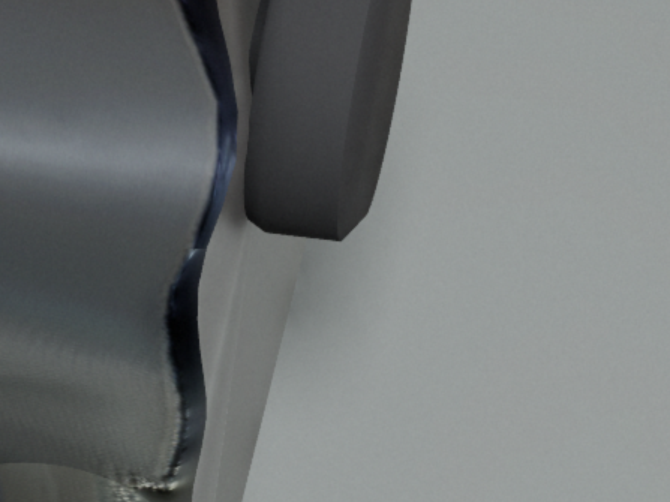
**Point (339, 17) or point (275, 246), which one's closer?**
point (339, 17)

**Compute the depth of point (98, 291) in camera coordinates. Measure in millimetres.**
537 millimetres

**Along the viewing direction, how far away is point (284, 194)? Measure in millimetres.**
580 millimetres

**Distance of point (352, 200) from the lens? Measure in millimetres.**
585 millimetres

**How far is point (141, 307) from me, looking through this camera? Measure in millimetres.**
535 millimetres

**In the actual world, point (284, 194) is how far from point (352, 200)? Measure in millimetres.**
15 millimetres

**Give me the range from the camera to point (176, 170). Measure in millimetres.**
527 millimetres

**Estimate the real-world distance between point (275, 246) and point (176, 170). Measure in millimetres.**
163 millimetres

